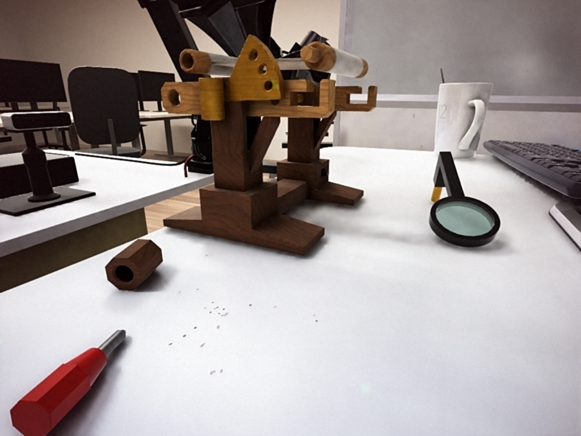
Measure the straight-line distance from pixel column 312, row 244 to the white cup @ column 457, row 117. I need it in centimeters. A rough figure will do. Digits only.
47
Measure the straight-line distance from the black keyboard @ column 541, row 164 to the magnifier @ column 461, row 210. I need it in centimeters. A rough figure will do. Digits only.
22
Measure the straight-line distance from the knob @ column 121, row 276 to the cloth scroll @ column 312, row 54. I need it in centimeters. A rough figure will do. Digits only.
17
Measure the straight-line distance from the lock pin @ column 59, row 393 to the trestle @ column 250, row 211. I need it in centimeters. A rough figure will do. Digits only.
15
